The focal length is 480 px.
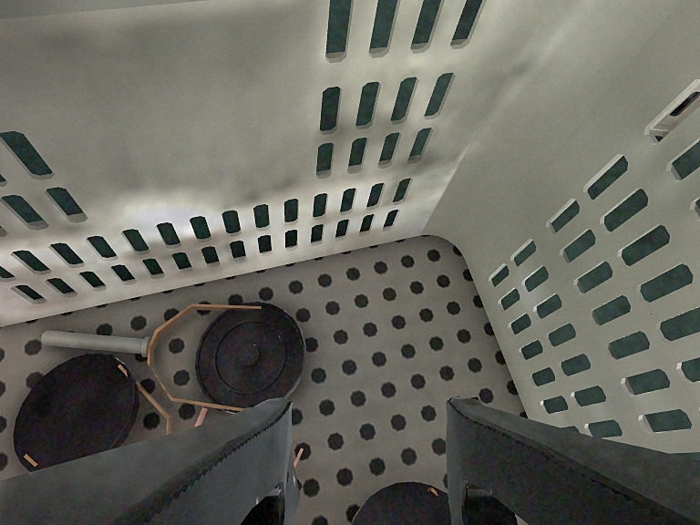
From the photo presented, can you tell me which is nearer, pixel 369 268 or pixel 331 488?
pixel 331 488

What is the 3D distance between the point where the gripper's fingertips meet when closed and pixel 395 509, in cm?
16.9

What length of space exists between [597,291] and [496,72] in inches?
4.25

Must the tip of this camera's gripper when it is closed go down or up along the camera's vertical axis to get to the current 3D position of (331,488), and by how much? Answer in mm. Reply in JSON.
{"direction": "down", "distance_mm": 101}

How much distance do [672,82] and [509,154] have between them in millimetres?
92

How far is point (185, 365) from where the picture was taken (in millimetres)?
290

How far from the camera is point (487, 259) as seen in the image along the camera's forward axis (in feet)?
1.016

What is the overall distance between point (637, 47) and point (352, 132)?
0.370 feet

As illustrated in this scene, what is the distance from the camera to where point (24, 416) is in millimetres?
263

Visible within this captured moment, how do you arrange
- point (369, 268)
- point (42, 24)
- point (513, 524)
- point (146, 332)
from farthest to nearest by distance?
point (369, 268) > point (146, 332) > point (42, 24) > point (513, 524)

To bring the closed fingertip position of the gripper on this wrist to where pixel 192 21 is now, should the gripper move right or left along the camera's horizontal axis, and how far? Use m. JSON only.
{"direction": "left", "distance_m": 0.050}

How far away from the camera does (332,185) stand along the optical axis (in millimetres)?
249

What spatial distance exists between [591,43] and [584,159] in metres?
0.047

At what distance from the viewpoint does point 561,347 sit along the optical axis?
25.3 centimetres

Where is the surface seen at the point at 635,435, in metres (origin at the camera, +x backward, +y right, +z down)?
(-0.214, 0.128, 0.077)

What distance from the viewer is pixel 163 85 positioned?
162mm

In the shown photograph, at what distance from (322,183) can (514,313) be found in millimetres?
143

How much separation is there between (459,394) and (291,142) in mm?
191

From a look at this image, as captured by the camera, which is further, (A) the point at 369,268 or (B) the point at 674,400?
(A) the point at 369,268

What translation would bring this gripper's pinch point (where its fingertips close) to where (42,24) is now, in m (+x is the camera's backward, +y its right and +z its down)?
(-0.054, -0.088, -0.094)

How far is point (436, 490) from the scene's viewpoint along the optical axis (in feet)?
0.758

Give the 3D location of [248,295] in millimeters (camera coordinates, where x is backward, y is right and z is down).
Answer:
(-312, -66, 22)

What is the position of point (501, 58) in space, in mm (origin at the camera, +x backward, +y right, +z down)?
(-196, 62, -84)

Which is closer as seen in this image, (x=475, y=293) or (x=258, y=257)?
(x=258, y=257)

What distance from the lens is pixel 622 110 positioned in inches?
7.29

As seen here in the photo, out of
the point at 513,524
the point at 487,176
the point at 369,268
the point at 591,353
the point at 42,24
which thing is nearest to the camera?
the point at 513,524

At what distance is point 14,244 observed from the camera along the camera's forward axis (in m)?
0.217
